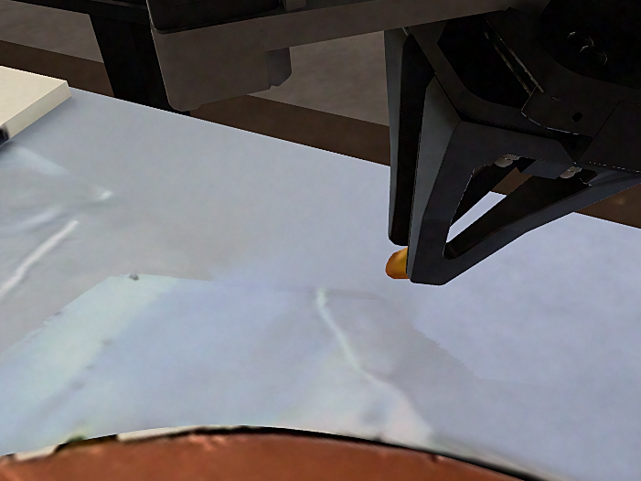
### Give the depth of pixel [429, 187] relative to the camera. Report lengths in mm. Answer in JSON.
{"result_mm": 207}

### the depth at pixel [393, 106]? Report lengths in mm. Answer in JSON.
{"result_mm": 229}

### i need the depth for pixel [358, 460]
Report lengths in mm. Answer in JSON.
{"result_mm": 252}

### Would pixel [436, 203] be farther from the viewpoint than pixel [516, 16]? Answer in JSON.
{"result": true}

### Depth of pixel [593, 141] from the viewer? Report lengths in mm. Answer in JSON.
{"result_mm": 164}

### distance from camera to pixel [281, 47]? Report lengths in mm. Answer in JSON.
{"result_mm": 172}

